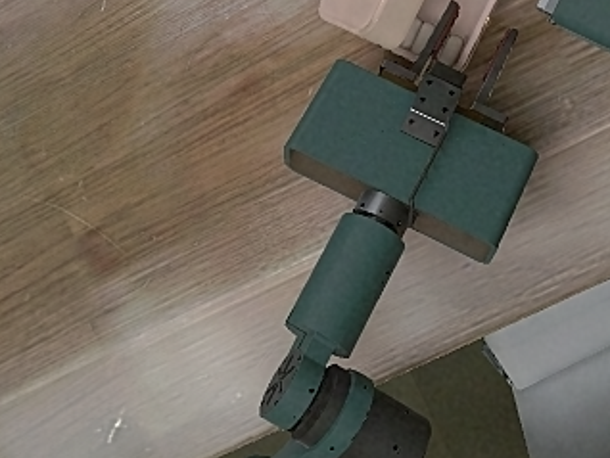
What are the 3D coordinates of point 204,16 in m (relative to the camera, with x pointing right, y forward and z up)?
(-0.077, 0.932, 0.163)

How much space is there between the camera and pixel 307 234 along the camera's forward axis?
0.930 m

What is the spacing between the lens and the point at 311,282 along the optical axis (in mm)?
784

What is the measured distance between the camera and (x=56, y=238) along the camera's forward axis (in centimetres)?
97.0

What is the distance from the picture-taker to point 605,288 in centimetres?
129.4

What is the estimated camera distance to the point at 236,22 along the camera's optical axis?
3.044 feet

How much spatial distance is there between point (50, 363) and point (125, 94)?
0.719 feet

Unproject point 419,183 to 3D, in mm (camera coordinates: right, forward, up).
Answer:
(74, 790, 30)

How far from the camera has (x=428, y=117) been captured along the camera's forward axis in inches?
31.77

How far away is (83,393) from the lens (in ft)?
3.201

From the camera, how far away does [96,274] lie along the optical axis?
966 millimetres

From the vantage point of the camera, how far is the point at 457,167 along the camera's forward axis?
2.624ft

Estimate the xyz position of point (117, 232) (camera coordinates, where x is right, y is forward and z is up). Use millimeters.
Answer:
(-145, 960, -2)
